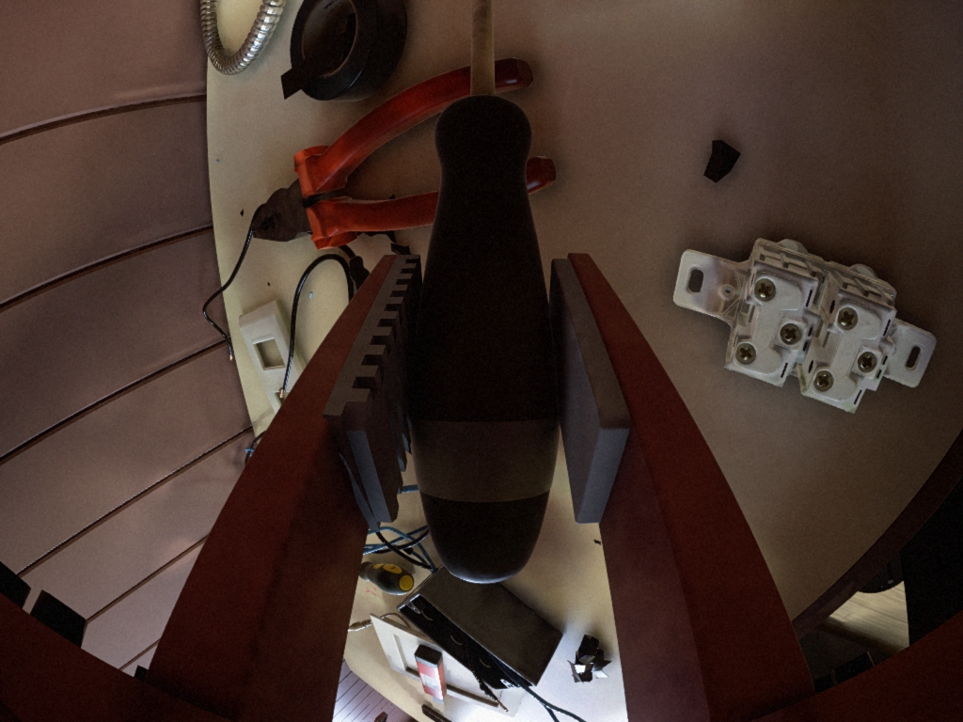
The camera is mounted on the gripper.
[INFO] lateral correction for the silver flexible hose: left
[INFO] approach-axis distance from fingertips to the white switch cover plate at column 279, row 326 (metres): 0.172
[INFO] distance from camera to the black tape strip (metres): 0.156
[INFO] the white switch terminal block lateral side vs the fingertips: right
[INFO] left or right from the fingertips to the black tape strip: left
